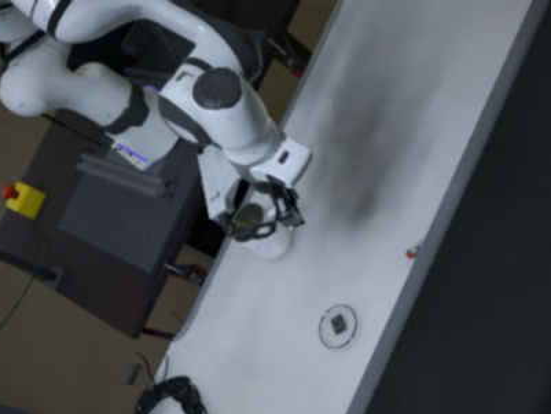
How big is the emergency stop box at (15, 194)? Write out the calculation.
Actual size ≈ 10.4 cm
Edge pixels: (2, 188), (39, 207)
Size in the image = sqrt((39 - 2)^2 + (207 - 188)^2) = 42 px
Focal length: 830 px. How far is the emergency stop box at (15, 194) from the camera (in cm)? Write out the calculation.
Depth = focal length * actual size / size in the image = 830 * 10.4 / 42 = 205.5 cm
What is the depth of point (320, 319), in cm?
150.8
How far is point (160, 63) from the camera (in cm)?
204.0
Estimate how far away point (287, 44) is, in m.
1.83
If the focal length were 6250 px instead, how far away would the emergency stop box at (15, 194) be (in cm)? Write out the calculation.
Depth = focal length * actual size / size in the image = 6250 * 10.4 / 42 = 1547.6 cm
